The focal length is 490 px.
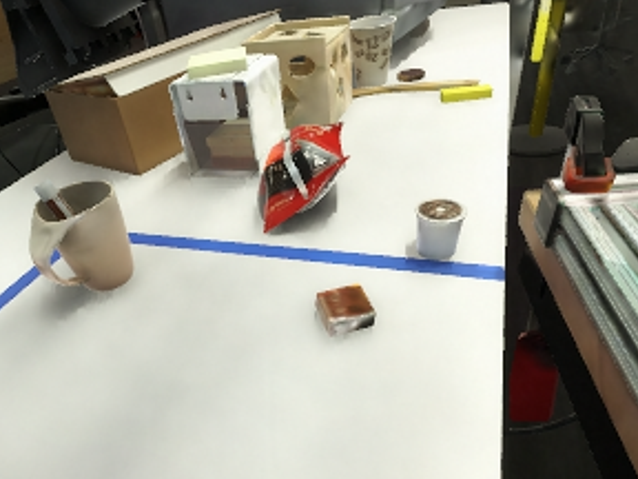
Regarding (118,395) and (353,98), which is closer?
(118,395)

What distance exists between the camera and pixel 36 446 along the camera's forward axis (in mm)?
338

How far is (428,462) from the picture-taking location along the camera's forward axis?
1.047 feet

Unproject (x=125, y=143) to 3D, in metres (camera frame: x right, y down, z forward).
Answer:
(-0.300, -0.144, 0.741)

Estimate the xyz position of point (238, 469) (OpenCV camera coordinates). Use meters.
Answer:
(-0.056, 0.158, 0.318)

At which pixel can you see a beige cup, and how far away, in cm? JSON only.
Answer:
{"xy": [96, 236], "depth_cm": 46.0}

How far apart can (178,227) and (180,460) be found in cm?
34.7

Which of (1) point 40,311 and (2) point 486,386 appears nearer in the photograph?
(2) point 486,386

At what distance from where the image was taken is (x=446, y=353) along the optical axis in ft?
1.320

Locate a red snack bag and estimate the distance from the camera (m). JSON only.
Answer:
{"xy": [293, 182], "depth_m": 0.578}

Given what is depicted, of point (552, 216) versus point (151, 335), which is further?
point (151, 335)

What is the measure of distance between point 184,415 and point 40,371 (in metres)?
0.157

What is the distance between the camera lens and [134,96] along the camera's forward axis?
726 mm

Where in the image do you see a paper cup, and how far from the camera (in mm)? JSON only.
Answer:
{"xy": [371, 36], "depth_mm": 966}

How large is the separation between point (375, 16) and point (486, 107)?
0.316 metres

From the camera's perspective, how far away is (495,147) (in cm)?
73.1

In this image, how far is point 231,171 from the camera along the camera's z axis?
0.735m

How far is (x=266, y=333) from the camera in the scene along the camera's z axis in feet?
1.425

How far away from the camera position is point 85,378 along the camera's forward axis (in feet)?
1.305

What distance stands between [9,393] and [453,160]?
594mm

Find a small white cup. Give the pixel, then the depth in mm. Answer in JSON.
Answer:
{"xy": [441, 233], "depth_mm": 494}
